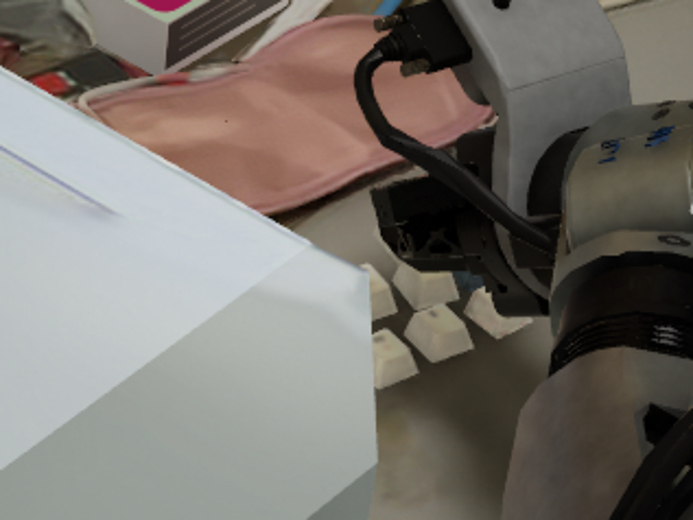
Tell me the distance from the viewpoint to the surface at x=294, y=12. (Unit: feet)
5.5

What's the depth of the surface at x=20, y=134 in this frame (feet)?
3.1

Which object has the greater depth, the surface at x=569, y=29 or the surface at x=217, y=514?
surface at x=569, y=29

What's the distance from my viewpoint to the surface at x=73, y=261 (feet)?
3.0

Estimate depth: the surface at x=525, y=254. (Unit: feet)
4.5

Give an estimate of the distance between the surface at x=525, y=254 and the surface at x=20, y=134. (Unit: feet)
1.4

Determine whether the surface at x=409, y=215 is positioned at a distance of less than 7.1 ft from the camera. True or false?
true

